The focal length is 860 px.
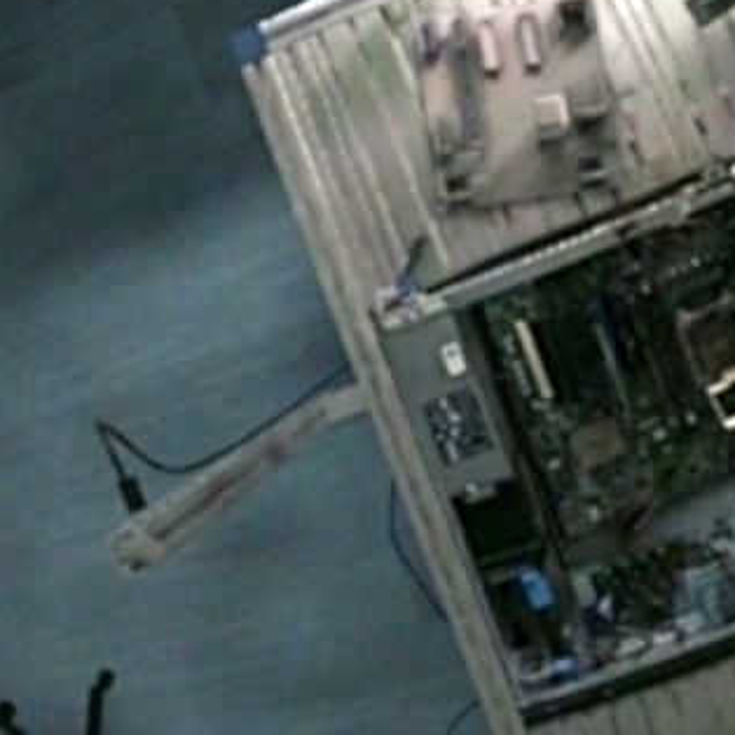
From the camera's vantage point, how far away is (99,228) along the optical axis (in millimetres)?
1877

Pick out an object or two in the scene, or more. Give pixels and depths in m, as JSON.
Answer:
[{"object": "parts holder plate", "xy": [520, 45], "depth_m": 0.893}]

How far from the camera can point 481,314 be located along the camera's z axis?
929mm

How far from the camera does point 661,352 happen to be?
0.901 metres

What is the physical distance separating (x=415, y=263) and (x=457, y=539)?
316mm

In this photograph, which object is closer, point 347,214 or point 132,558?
point 132,558

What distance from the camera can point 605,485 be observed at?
93.1 cm

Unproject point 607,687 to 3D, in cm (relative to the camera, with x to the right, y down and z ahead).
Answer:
(23.6, 32.5, 80.6)

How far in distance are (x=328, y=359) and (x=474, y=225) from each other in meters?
0.918

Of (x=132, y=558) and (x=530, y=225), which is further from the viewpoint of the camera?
(x=530, y=225)

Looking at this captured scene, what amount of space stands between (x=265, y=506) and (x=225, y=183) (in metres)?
0.718

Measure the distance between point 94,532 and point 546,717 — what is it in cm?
143.8

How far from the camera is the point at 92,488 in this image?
1.981m

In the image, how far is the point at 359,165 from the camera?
3.118 feet

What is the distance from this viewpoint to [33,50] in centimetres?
184.1

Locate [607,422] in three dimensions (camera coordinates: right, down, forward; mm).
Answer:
(256, 65, 910)

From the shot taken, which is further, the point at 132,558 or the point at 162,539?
the point at 162,539

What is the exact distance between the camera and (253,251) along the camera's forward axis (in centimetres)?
182.2
